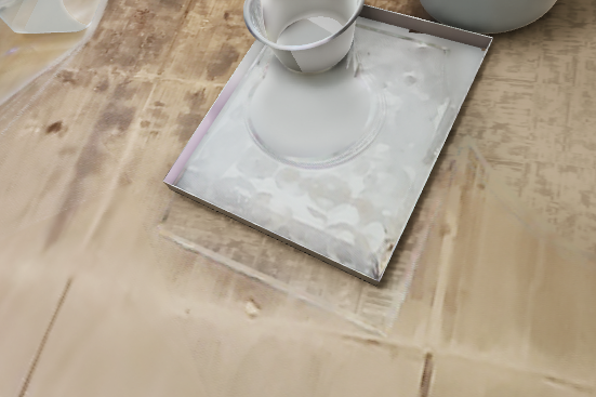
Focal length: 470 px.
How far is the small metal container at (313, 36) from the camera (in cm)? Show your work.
True size: about 12.8 cm
Edge pixels: (253, 36), (353, 36)
Size in pixels = 353 - 253 = 100 px
Depth = focal length * true size / size in pixels = 470 * 12.8 / 100 = 60.2 cm
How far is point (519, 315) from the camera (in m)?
0.47
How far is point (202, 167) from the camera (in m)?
0.59
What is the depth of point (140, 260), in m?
0.57
